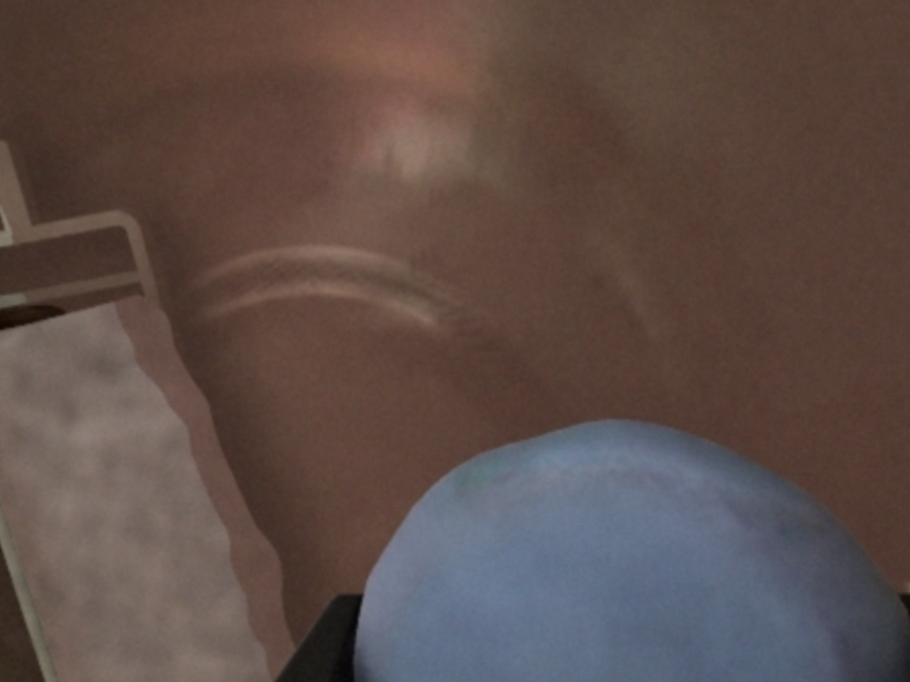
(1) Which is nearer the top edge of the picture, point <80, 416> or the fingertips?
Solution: point <80, 416>
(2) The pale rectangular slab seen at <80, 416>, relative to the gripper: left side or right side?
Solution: left
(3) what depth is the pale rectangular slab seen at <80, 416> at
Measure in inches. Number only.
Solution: 5.4
